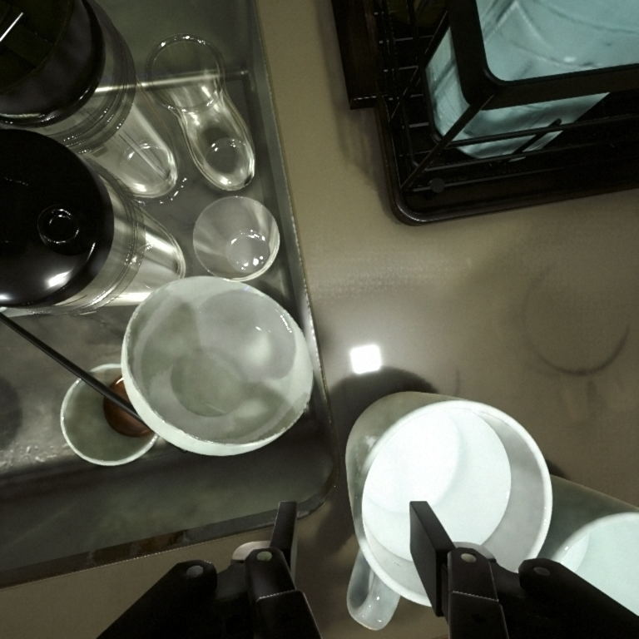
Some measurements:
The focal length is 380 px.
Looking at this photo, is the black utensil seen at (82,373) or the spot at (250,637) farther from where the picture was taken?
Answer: The black utensil seen at (82,373).
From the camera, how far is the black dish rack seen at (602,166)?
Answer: ~246 millimeters.
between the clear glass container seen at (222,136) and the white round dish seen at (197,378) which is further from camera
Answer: The white round dish.
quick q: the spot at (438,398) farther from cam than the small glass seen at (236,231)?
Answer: No.
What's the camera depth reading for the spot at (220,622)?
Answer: ~102 millimeters.
